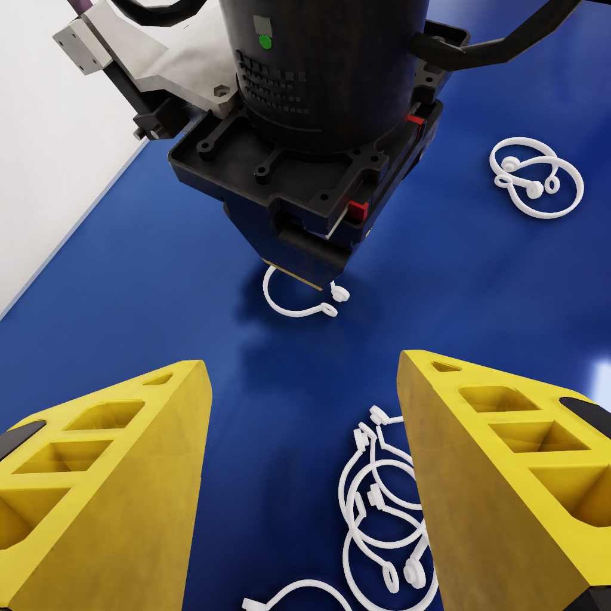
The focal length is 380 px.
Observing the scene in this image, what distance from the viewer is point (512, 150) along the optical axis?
284 mm

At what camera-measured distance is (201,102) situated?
131 mm

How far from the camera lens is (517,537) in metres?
0.05

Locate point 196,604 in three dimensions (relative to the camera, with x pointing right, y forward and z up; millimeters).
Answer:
(-53, 182, -144)

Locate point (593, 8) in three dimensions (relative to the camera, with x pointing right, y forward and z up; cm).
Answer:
(26.5, 34.6, 27.4)

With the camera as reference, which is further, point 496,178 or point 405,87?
point 496,178

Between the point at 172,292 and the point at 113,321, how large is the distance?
0.04 meters

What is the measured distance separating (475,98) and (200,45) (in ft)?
0.84

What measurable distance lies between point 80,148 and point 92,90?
39 mm

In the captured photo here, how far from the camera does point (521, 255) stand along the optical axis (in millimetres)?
247

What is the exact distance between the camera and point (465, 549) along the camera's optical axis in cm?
6.4

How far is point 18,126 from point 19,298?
0.360 ft

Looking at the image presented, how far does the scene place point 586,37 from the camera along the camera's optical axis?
331 mm

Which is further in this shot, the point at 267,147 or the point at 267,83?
the point at 267,147

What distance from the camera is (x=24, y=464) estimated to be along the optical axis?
5.7cm

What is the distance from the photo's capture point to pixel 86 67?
14.5 cm

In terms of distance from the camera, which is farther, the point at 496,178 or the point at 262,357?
the point at 496,178
